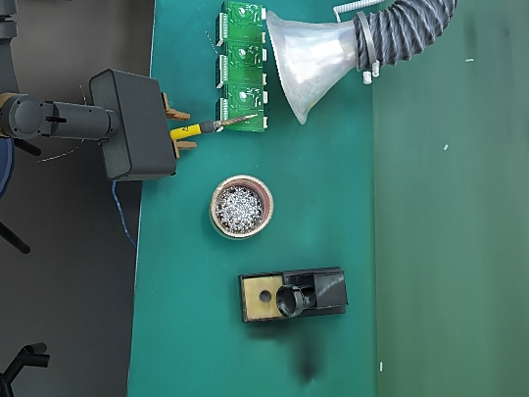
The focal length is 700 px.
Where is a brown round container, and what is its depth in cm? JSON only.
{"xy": [244, 179], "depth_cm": 100.2}
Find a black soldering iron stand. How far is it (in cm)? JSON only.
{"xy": [296, 292], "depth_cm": 94.8}
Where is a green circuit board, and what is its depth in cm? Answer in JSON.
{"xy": [244, 60], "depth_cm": 108.0}
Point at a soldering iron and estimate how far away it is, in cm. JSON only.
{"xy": [210, 127], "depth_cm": 102.6}
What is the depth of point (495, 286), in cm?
110.4
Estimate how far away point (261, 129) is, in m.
1.061
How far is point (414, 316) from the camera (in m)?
1.067
